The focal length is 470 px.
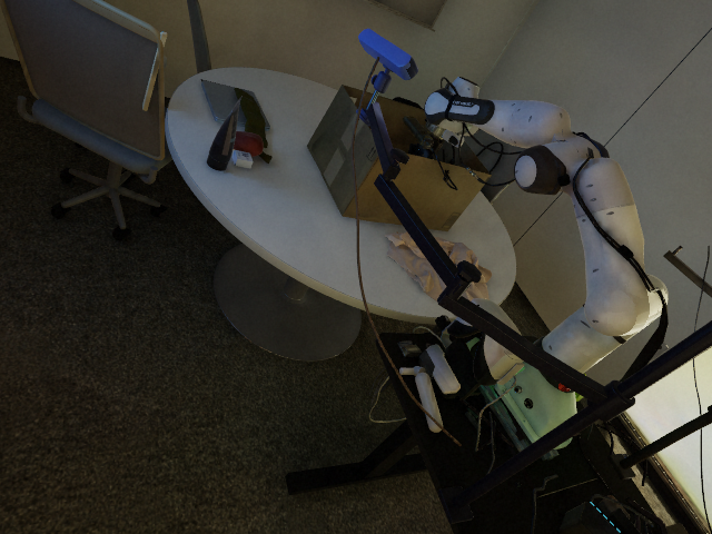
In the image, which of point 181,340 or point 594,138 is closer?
point 181,340

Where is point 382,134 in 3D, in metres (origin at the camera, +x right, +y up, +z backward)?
(0.045, 0.228, -0.804)

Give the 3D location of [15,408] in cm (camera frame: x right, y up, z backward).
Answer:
(-97.5, -40.5, -133.0)

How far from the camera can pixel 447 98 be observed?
1253 millimetres

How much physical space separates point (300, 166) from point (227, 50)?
167.3 cm

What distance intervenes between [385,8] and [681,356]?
287.1cm

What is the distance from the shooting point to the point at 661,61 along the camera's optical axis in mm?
2586

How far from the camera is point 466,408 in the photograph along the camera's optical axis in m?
1.091

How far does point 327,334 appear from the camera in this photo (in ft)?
6.825

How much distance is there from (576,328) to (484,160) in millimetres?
1539

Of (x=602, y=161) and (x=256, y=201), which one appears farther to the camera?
(x=256, y=201)

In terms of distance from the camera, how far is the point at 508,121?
43.87 inches

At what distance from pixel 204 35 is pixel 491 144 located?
4.552 ft

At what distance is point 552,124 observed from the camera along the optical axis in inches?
40.60

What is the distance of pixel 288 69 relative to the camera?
3.024m

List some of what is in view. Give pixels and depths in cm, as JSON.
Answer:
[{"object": "dark pointed cone", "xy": [225, 135], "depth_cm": 124.7}, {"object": "chair", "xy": [107, 108], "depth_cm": 150.5}]

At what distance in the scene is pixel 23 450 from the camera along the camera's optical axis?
1.272 metres

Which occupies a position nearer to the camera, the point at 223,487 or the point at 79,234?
the point at 223,487
